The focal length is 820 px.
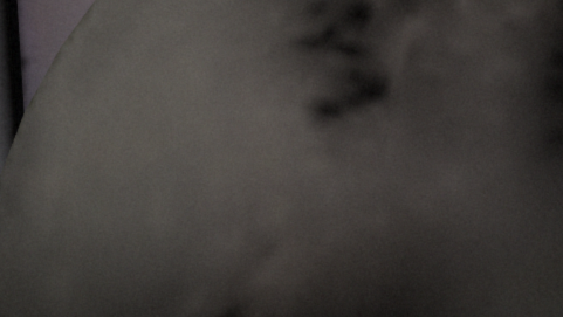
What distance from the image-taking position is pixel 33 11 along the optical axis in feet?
0.63

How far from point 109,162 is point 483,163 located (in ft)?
0.10

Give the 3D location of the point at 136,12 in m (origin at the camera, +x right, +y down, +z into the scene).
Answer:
(-0.011, -0.011, 0.064)

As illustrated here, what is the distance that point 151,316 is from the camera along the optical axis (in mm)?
68

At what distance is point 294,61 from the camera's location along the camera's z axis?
0.07m

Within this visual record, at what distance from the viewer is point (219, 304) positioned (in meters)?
0.07

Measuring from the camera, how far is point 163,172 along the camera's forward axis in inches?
2.66

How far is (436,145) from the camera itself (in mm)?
70

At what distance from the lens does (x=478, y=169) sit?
0.07 m

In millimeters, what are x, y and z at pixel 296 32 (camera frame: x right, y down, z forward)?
(1, -10, 66)

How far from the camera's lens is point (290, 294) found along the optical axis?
0.07 metres

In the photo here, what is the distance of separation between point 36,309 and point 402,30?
1.49 inches

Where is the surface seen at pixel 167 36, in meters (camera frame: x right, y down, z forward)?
(-0.009, -0.010, 0.065)

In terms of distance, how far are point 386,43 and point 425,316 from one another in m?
0.02

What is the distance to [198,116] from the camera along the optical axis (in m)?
0.07

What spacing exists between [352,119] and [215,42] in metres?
0.01

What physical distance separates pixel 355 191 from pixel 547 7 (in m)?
0.02
